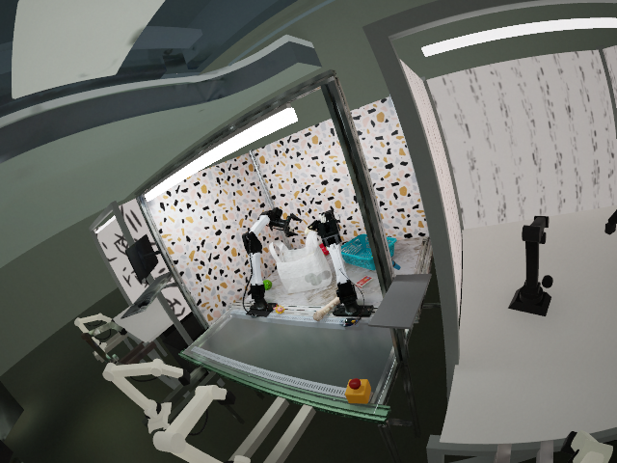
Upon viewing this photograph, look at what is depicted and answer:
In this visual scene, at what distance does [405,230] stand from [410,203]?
20.3 cm

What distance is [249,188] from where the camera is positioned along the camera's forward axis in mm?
2075

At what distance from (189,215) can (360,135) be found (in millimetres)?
1226

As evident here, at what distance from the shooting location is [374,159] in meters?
1.68

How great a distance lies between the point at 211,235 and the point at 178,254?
0.949 feet

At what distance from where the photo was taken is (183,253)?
5.063 feet

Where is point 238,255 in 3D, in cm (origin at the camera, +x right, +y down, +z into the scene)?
(-51.0, 17.2, 190.8)

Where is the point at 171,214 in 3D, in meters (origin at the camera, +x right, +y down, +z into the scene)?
(-0.847, -0.104, 1.506)

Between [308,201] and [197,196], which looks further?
[308,201]

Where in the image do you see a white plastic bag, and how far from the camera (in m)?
(301, 269), 1.533 m

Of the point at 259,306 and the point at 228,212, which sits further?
the point at 228,212

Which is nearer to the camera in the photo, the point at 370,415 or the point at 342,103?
the point at 342,103

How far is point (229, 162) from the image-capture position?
194.5cm

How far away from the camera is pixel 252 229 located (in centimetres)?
160.1

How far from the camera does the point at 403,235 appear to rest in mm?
1805

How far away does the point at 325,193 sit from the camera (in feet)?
6.47

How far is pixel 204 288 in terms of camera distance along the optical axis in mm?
1627

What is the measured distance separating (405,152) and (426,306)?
1179 mm
